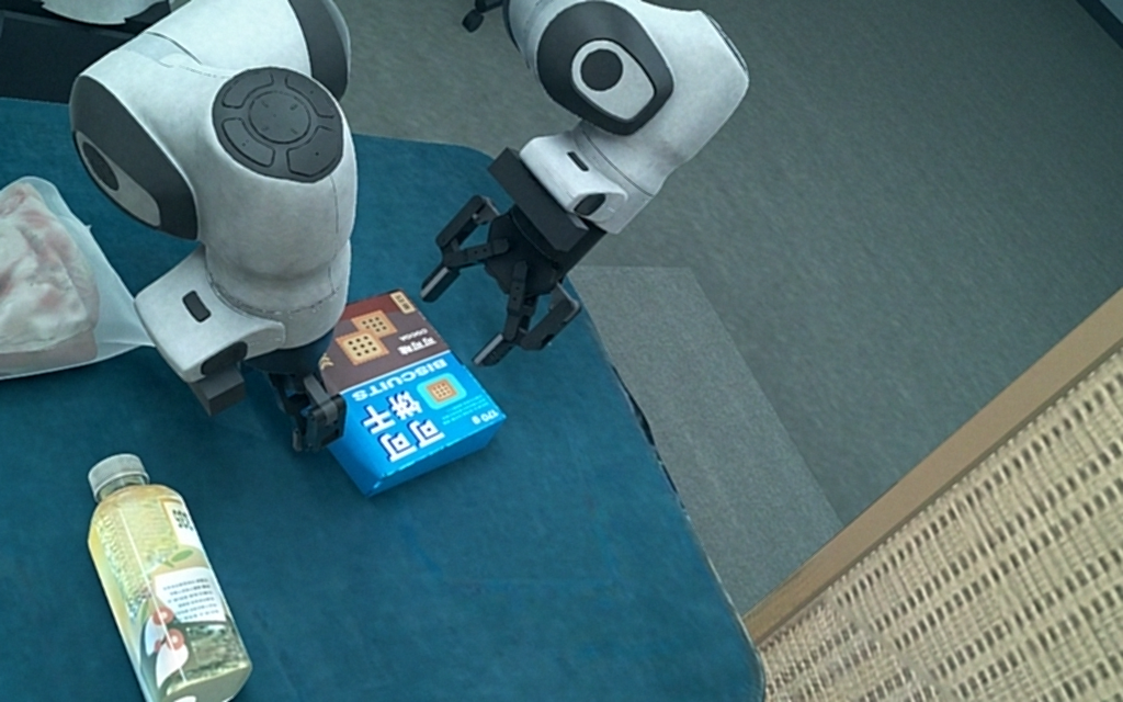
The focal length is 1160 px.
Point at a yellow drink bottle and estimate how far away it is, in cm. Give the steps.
Pixel: (157, 612)
Opposite edges: (113, 612), (214, 574)
Size in pixels = sqrt((214 - 113)^2 + (612 - 574)^2) = 108 px
Real size: about 6.8 cm
Depth = focal length * real size / size in pixels = 1160 * 6.8 / 108 = 73.0 cm
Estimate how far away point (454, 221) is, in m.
1.018
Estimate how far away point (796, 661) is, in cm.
110.9
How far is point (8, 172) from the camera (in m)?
0.971
